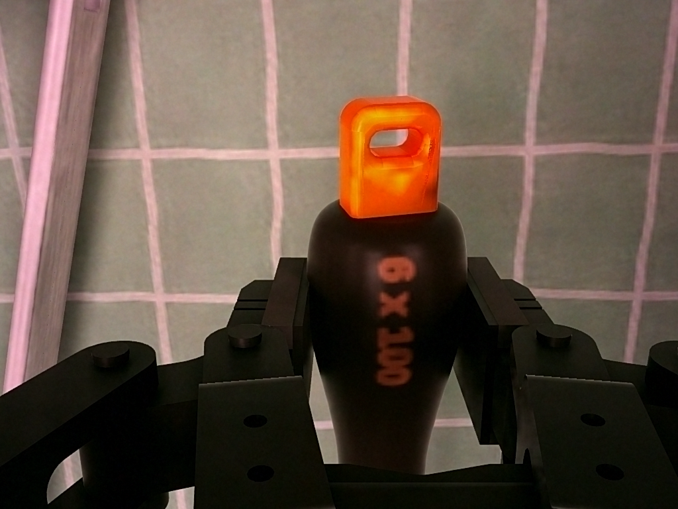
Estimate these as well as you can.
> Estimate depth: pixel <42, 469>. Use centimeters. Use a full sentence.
From where the picture was taken, pixel <42, 469> is about 7.9cm away.
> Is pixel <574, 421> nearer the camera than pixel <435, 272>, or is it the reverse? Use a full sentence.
In the depth comparison of pixel <574, 421> and pixel <435, 272>, the closer one is pixel <574, 421>.
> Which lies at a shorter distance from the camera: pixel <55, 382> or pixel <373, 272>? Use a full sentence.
Of pixel <373, 272> and pixel <55, 382>, the one nearer the lens is pixel <55, 382>.
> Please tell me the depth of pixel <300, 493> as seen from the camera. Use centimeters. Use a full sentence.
From the lens, pixel <300, 493> is about 6.2cm away.
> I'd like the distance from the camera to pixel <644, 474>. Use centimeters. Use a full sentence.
The distance between the lens and pixel <644, 474> is 6.4cm.
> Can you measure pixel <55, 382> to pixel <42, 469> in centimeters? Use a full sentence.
A string stretched from pixel <55, 382> to pixel <42, 469> would measure 1.4cm.
